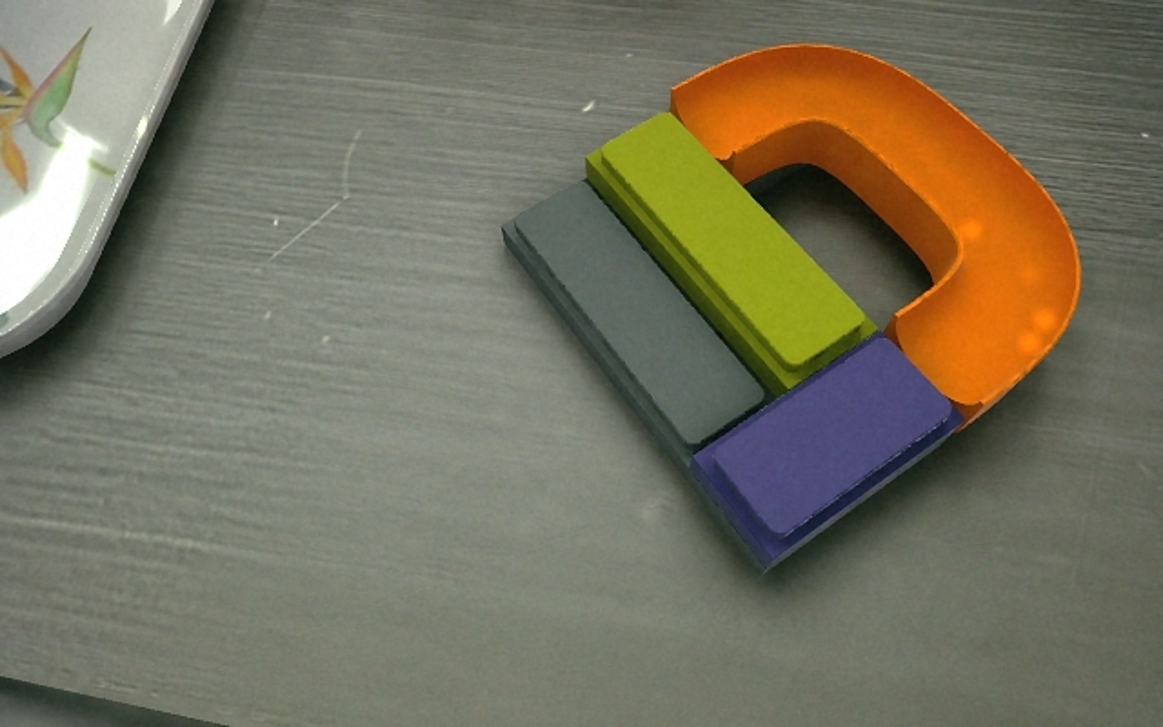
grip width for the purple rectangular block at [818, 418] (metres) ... 0.03
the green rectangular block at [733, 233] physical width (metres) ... 0.03
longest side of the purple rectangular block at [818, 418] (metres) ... 0.06
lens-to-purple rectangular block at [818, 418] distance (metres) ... 0.21
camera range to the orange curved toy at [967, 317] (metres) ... 0.22
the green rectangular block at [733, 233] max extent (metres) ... 0.09
